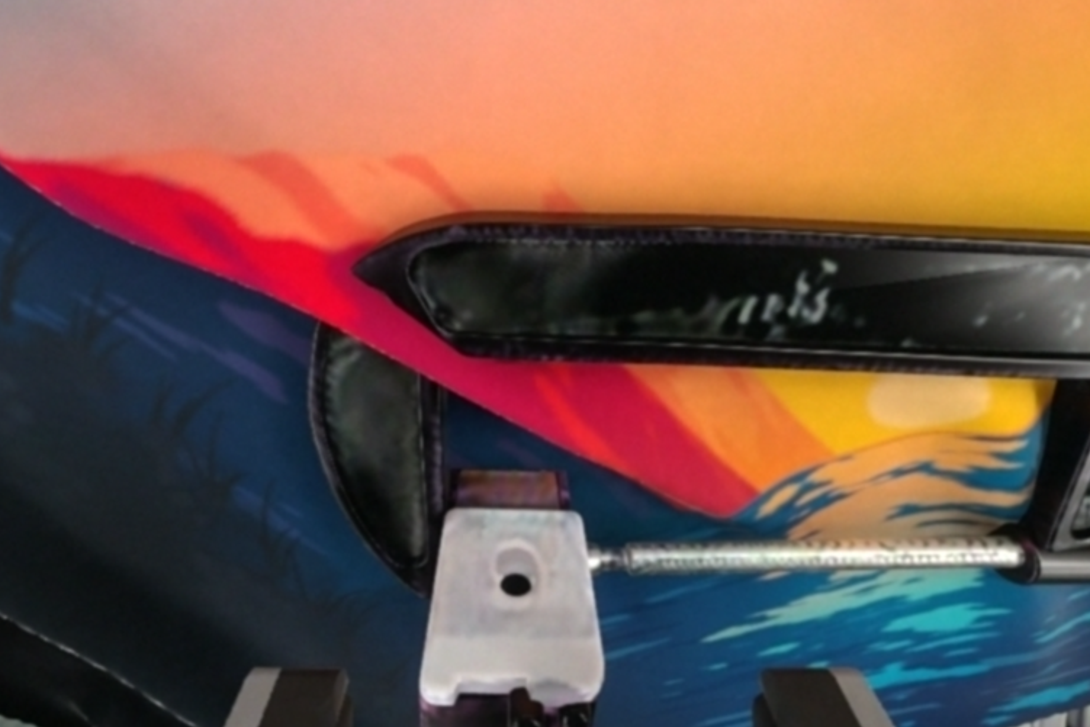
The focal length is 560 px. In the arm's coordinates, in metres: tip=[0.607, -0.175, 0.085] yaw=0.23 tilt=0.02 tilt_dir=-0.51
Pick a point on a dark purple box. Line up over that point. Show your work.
Dark purple box: pixel (531, 682)
Where the gripper would land: (530, 401)
Offset right in the image ≈ -0.002 m
Offset up in the image ≈ -0.038 m
Image right, in the arm's axes = (cos(yaw), sin(yaw)) = (cos(0.23), sin(0.23)) = (0.974, 0.228)
Image up, in the arm's axes = (-sin(yaw), cos(yaw)) = (-0.228, 0.974)
Move = offset right × image right + offset up × image up = -0.002 × (0.974, 0.228) + (-0.038) × (-0.228, 0.974) = (0.007, -0.037) m
New position = tip + move = (0.607, -0.175) + (0.007, -0.037) = (0.614, -0.212) m
Length of the move = √(0.007² + (-0.037)²) = 0.038 m
Lined up to begin with (within 0.02 m)? 0.038 ≥ 0.02, so no
